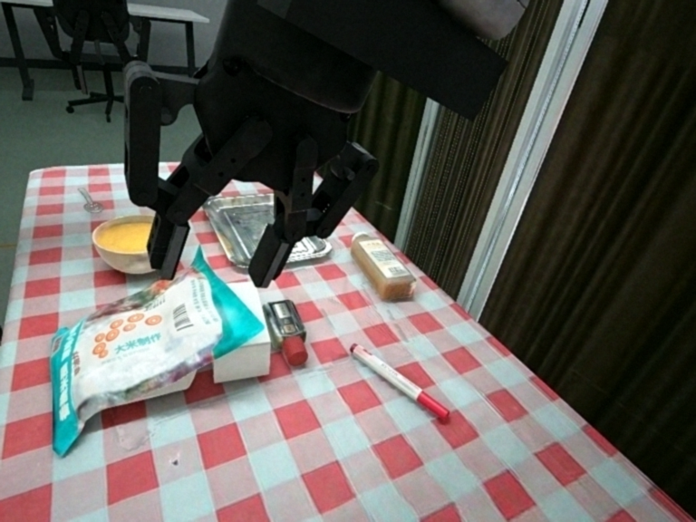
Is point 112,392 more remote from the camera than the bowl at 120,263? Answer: no
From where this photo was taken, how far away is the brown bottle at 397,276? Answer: about 65.1 centimeters
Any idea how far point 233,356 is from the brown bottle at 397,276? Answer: about 28.8 centimeters
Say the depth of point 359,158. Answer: about 24.7 centimeters
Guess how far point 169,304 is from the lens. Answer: about 47.4 centimeters
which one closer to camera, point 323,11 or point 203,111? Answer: point 323,11
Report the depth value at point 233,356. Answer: about 46.5 centimeters
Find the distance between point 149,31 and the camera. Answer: about 58.9 centimeters
